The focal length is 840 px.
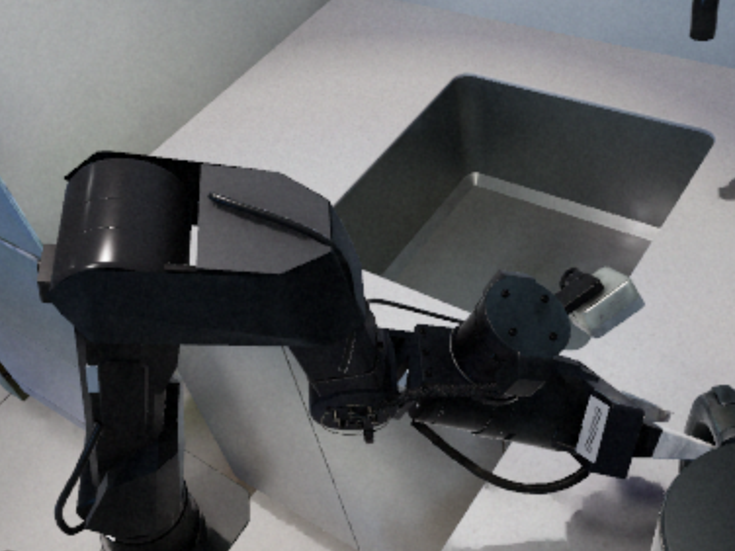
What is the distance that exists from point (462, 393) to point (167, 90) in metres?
0.859

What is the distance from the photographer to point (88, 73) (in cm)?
110.4

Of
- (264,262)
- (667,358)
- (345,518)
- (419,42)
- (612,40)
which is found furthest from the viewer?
(345,518)

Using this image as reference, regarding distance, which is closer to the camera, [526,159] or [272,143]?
[272,143]

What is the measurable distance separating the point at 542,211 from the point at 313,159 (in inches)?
15.04

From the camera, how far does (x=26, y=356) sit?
5.693 feet

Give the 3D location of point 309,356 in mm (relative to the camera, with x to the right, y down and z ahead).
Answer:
(-33, 46, 480)

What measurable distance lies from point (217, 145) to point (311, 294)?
0.852m

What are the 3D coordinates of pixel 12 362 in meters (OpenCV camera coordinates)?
(-0.787, 0.193, 1.862)

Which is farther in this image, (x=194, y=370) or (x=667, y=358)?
(x=194, y=370)

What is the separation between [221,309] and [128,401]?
13.6 centimetres

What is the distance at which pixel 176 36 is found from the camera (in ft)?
3.956

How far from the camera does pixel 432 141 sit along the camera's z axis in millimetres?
1257

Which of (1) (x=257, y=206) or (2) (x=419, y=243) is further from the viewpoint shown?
(2) (x=419, y=243)

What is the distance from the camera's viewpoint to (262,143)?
1.211 metres

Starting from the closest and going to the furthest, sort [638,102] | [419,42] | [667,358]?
[667,358], [638,102], [419,42]

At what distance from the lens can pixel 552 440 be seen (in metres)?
0.573

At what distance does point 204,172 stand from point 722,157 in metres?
0.810

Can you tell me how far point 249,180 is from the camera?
0.426 meters

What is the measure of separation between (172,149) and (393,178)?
327mm

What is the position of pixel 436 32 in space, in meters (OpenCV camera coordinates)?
(0.109, -0.382, 1.337)

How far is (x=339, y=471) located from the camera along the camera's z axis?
4.328 ft

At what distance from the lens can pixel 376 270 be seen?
4.077 ft
